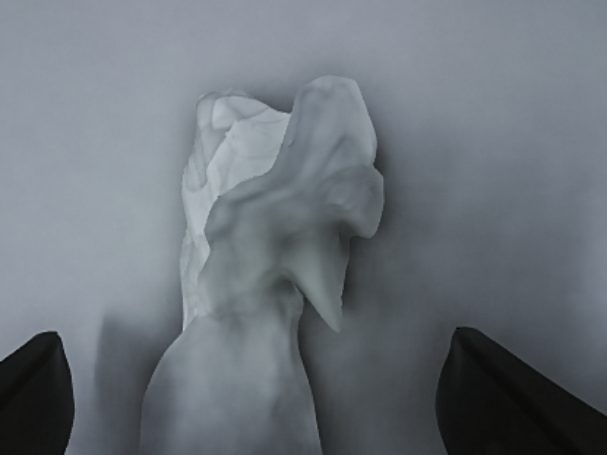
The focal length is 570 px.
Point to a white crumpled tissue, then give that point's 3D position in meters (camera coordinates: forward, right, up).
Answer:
[256,192], at (0.109, -0.009, 0.006)

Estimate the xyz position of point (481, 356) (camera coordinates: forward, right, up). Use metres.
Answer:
(0.105, 0.032, -0.024)

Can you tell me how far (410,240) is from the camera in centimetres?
14.3

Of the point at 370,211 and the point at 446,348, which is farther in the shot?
the point at 446,348

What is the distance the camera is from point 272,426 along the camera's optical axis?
12.8cm

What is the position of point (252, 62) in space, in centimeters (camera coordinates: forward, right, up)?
(13.9, -1.3, 3.9)

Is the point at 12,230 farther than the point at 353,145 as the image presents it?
Yes

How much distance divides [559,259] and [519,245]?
0.011 meters

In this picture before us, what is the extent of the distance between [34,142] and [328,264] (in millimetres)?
76

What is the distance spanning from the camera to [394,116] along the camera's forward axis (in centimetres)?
14.2

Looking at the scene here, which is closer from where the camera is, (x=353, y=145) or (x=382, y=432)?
(x=353, y=145)

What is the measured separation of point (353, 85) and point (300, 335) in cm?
6.3

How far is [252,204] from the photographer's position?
112mm

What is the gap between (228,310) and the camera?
12.4 centimetres

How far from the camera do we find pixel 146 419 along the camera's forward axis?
0.389 ft

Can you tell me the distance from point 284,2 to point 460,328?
8.5cm

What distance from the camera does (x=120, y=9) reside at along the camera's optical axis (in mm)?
136

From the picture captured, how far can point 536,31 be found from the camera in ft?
0.474
